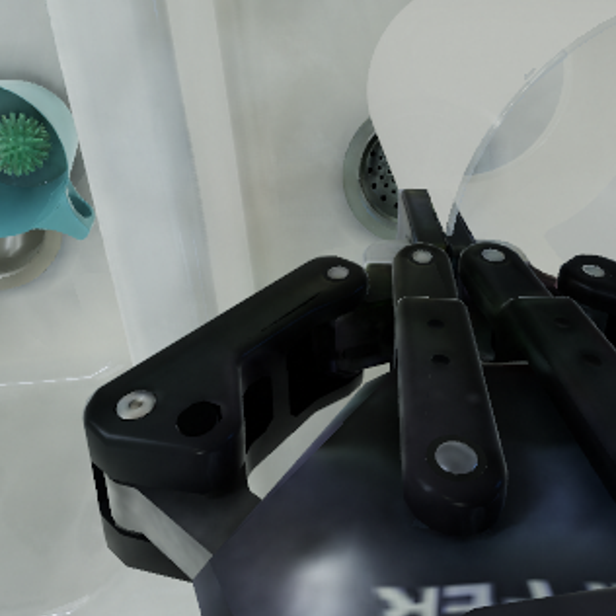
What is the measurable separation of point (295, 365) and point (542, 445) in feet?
0.181

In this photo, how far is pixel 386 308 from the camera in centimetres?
12.3

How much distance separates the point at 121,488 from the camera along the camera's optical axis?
0.302 feet

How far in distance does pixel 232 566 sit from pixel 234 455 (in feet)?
0.055

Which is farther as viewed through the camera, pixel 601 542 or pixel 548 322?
pixel 548 322

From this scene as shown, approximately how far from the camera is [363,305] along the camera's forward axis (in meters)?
0.121

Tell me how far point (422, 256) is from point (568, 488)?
0.183ft

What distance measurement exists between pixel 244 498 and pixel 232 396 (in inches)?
0.52

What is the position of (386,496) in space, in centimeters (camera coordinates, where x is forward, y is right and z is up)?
(8.0, 1.0, -2.2)

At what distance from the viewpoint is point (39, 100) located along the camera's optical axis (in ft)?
1.143

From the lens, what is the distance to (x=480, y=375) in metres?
0.089

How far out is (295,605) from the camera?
0.229 feet

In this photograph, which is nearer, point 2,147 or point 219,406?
point 219,406

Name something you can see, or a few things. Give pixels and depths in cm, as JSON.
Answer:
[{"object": "small green spiky ball", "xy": [14, 149], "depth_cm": 36.7}]

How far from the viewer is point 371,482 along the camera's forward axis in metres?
0.082

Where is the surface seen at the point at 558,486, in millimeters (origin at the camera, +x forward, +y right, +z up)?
(81, 32, -22)

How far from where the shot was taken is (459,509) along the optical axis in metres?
0.073

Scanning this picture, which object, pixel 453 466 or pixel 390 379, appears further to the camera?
pixel 390 379
